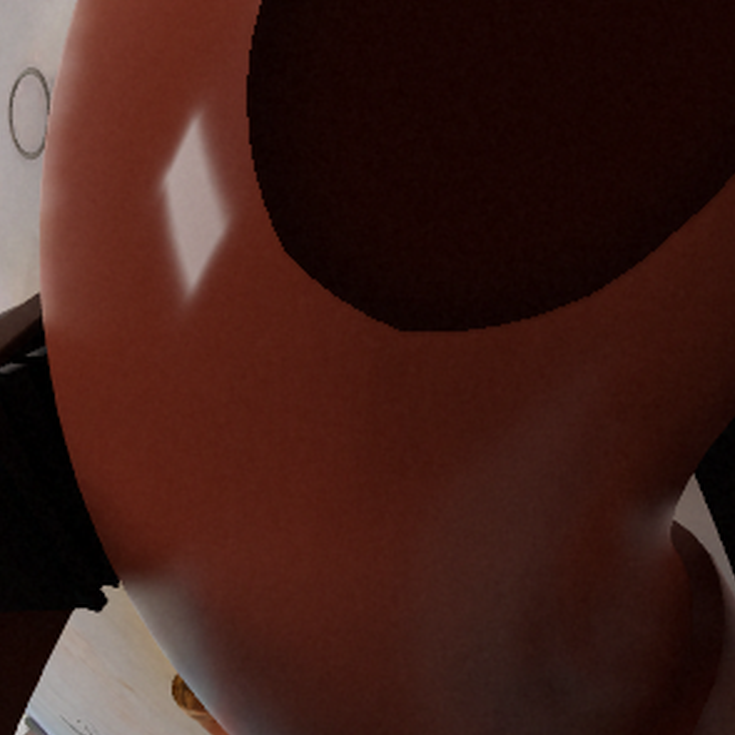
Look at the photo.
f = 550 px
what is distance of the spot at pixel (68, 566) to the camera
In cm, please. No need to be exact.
Maybe 4 cm.
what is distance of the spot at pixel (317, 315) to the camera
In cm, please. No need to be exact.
Maybe 2 cm.
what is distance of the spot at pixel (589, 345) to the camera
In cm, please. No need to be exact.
Maybe 2 cm.
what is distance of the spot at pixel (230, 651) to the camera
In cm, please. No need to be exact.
Maybe 3 cm.
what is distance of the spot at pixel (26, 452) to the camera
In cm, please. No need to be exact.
Maybe 4 cm.
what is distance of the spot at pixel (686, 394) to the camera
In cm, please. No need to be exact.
Maybe 2 cm.
